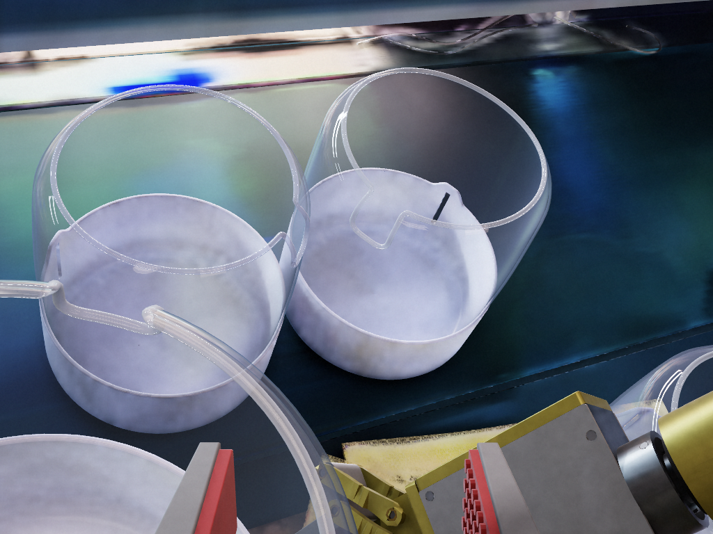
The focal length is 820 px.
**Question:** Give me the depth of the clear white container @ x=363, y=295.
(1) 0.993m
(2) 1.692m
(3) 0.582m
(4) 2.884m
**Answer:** 3

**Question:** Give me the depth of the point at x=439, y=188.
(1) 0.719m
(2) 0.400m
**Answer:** 1

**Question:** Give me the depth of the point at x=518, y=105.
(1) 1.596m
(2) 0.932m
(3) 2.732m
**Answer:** 2

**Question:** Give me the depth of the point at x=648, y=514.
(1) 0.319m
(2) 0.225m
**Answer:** 1

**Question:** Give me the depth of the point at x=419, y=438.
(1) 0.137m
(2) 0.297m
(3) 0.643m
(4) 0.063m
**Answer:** 3

